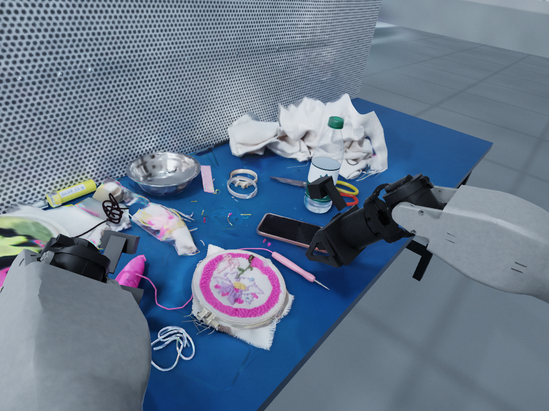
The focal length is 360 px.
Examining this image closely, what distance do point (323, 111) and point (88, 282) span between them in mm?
847

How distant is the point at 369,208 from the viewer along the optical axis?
0.528m

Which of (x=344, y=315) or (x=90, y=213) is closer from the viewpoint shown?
(x=344, y=315)

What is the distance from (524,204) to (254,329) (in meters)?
0.415

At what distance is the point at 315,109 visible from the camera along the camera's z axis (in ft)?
3.366

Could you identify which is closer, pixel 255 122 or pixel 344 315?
pixel 344 315

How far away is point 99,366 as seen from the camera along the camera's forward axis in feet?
0.755

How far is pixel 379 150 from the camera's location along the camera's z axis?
3.532 ft

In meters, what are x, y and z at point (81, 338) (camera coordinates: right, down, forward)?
(-0.123, 0.085, 0.239)

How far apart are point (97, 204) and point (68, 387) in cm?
63.5

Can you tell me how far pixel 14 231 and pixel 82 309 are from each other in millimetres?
508

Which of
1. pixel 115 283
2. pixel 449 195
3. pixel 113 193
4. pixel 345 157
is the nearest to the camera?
pixel 115 283

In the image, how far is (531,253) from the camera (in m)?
0.391

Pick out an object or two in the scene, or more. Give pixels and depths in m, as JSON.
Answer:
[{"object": "embroidery hoop", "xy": [236, 305], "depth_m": 0.601}, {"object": "crumpled white cloth", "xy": [255, 138], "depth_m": 1.092}, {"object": "steel bowl", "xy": [149, 168], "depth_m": 0.909}, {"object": "black smartphone", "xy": [295, 230], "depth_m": 0.795}]

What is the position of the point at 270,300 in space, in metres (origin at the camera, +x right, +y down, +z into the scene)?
(-0.007, 0.160, 0.620)

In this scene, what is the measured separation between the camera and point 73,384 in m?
0.210

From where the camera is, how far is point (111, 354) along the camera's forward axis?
0.244m

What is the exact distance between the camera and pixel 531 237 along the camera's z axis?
386mm
